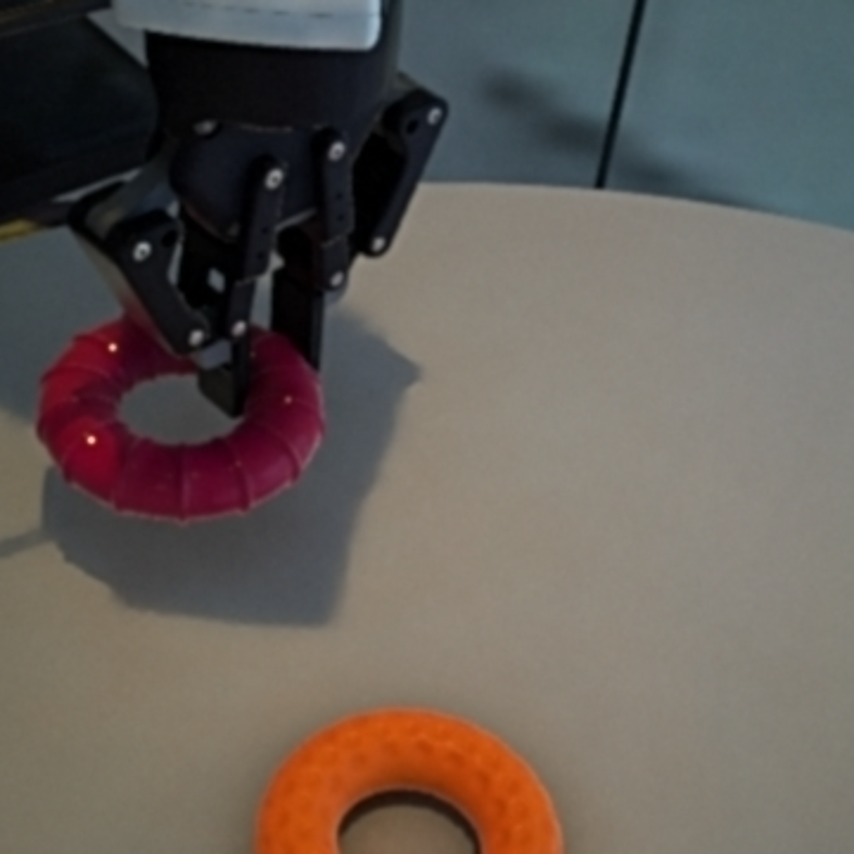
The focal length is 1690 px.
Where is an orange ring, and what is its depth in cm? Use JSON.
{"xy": [326, 786], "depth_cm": 48.9}
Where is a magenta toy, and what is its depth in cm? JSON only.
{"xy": [281, 378], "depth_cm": 56.6}
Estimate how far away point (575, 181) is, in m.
1.71
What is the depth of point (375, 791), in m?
0.51
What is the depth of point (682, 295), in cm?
70.6
